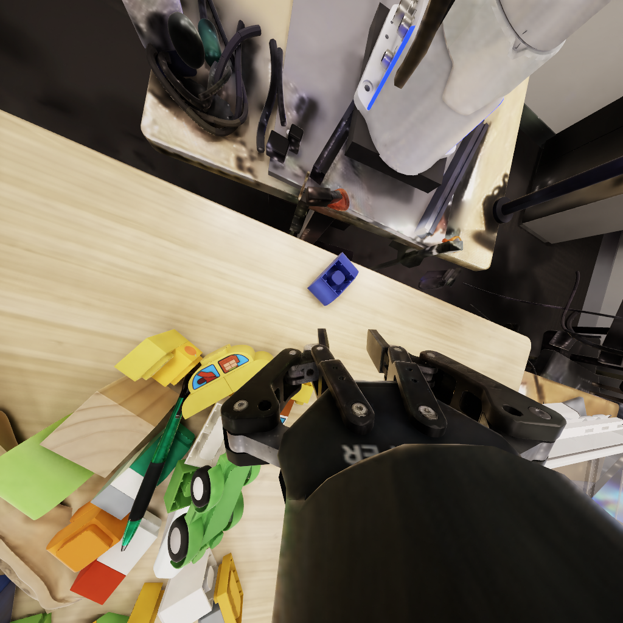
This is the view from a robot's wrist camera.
### What is the direct line distance between the blue toy block at pixel x=330, y=277 and the yellow toy block at pixel x=169, y=352 in millimetres?
175 mm

### Assess if pixel x=138, y=530 is at a larger distance from the camera than the orange block at pixel x=86, y=527. True or false?
True

### Compute the depth of the wooden block at pixel x=101, y=451 in camera coordinates. Give it in millimetres.
142 mm

### How far does the camera sit from the yellow toy block at pixel x=169, y=352 in millimetres?
160 mm

### What depth would a depth sensor at the camera report for the green toy car at pixel x=211, y=505 in millimetres?
155 mm

### What depth does the camera see pixel x=73, y=535 at in millimetres?
151 mm

